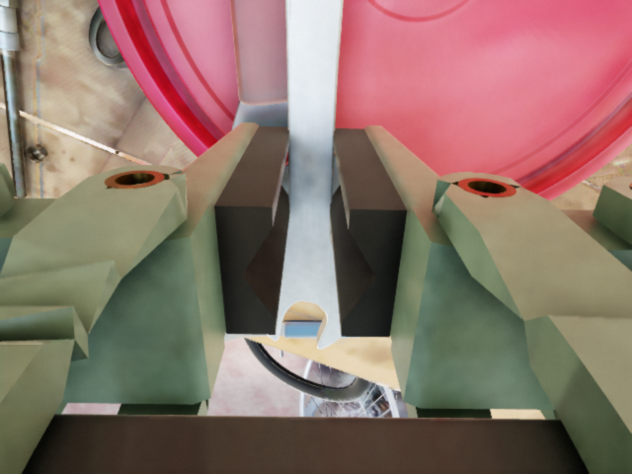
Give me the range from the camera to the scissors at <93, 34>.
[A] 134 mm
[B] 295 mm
[B] 295 mm
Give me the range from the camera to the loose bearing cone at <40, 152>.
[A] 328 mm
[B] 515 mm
[A] 328 mm
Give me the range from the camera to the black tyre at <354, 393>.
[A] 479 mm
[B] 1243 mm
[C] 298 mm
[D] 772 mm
[B] 1243 mm
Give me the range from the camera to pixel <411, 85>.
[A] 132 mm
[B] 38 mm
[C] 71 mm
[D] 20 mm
[A] 132 mm
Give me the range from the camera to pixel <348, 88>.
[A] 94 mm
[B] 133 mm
[B] 133 mm
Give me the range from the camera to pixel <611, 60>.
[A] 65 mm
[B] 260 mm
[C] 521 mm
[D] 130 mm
[D] 130 mm
